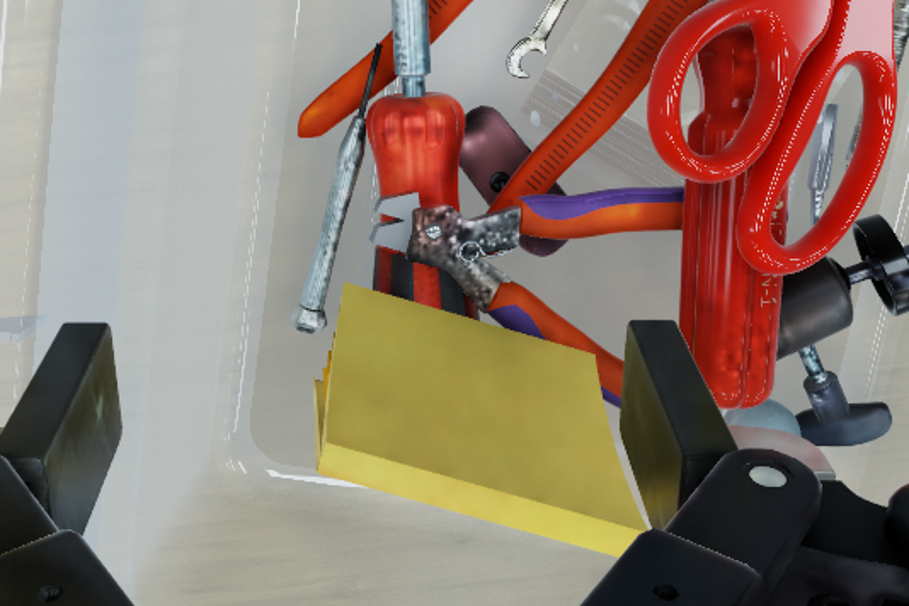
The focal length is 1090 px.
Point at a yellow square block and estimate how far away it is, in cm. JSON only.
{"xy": [482, 434], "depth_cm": 26.3}
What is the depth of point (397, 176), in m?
0.30
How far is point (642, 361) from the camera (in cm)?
15.8
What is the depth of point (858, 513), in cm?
12.8
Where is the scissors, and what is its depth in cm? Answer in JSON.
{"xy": [850, 4], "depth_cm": 28.2}
